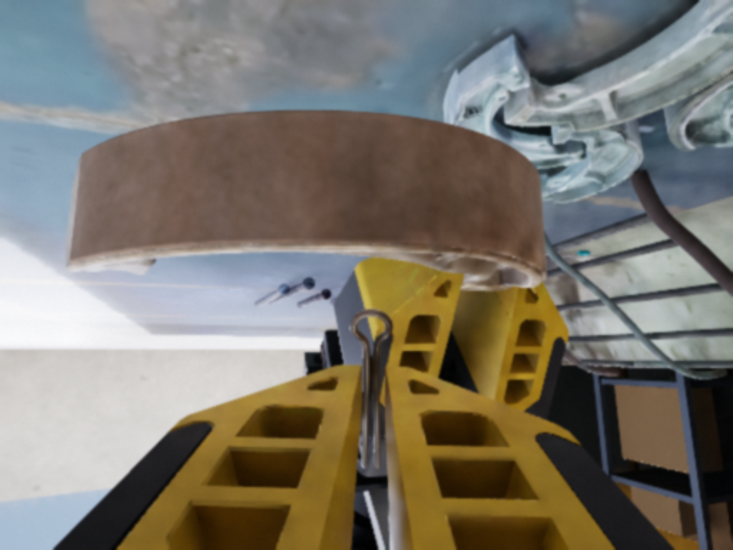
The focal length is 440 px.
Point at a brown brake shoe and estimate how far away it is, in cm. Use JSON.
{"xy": [245, 162], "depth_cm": 7.6}
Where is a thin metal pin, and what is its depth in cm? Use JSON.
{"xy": [375, 404], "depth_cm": 9.5}
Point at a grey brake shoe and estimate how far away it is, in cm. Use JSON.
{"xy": [617, 95], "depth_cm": 22.7}
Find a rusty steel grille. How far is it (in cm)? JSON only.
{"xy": [652, 208], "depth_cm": 34.7}
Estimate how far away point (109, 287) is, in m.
0.883
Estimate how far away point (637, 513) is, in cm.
4.7
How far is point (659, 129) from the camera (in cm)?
29.2
